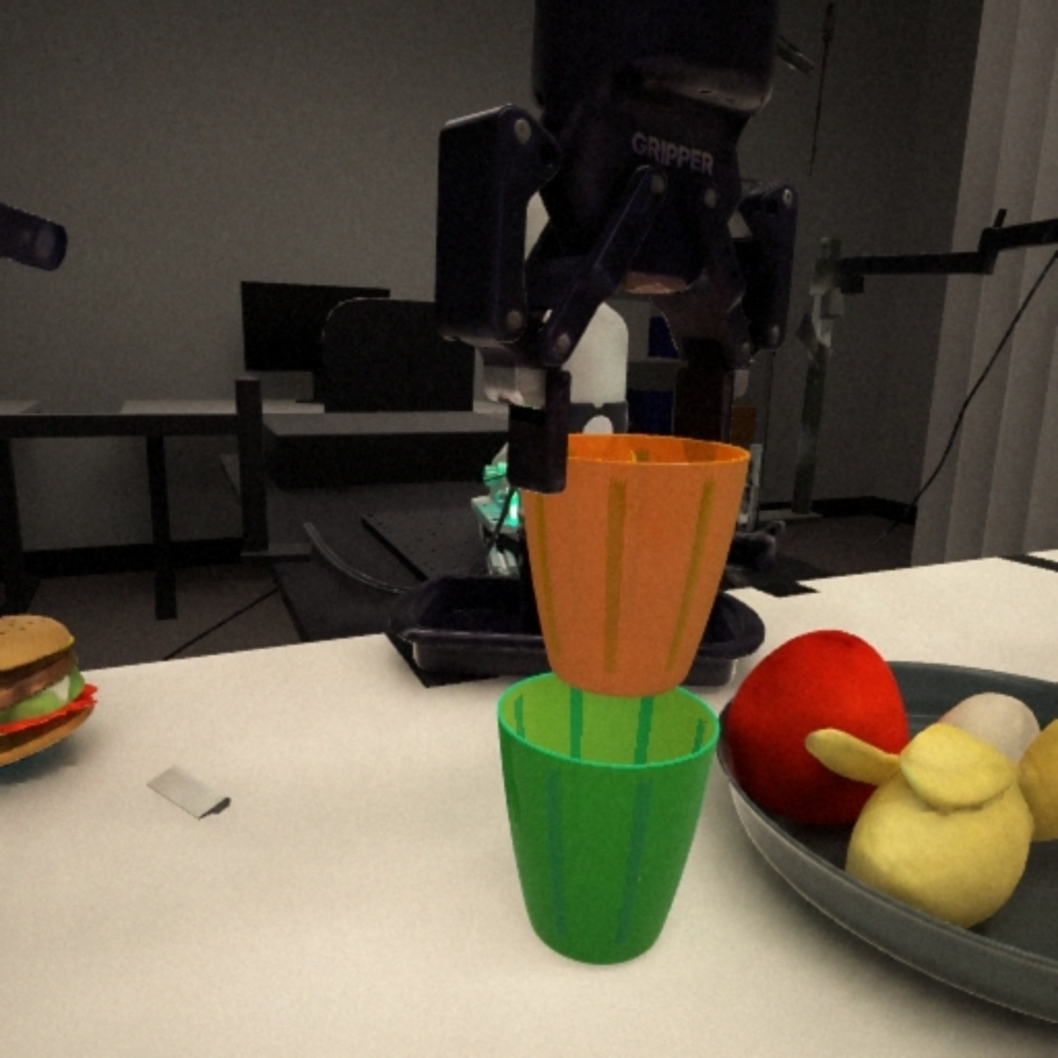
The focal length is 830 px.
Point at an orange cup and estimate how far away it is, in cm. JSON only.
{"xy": [670, 501], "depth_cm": 24.8}
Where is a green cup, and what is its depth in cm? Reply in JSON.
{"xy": [643, 761], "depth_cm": 32.3}
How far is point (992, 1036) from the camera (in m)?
0.26
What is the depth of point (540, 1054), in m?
0.25
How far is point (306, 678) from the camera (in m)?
0.52
